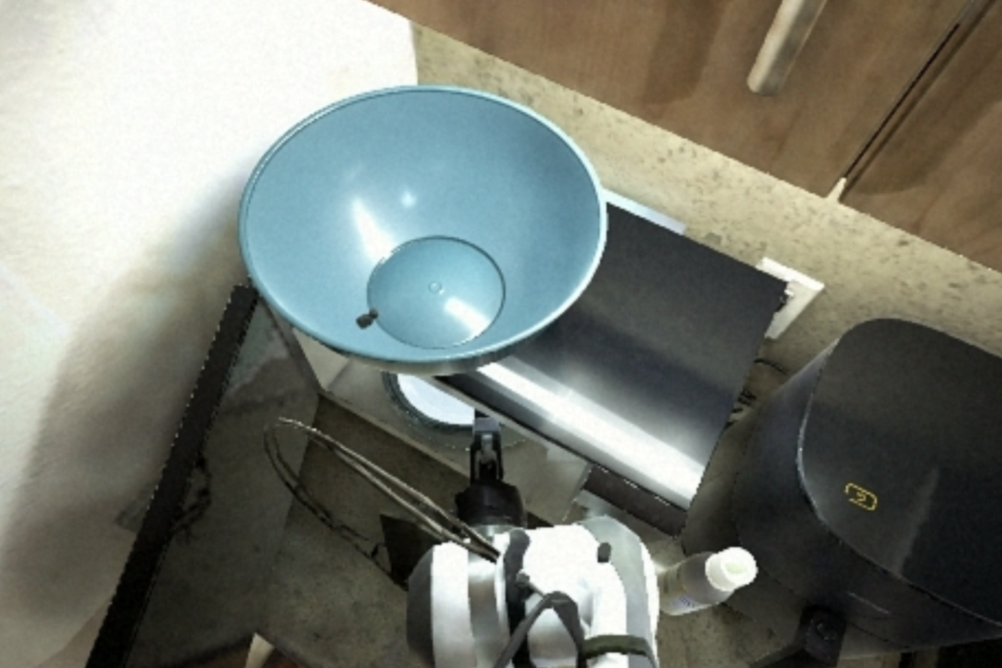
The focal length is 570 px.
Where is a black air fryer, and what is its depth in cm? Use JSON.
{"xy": [956, 517], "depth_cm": 48.3}
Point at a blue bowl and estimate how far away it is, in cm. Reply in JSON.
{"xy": [438, 242], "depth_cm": 60.0}
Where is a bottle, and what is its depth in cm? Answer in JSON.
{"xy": [688, 585], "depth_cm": 59.7}
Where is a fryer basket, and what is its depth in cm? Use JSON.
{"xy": [811, 638], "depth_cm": 55.6}
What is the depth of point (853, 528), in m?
0.475
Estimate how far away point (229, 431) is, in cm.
53.2
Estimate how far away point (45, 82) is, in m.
0.364
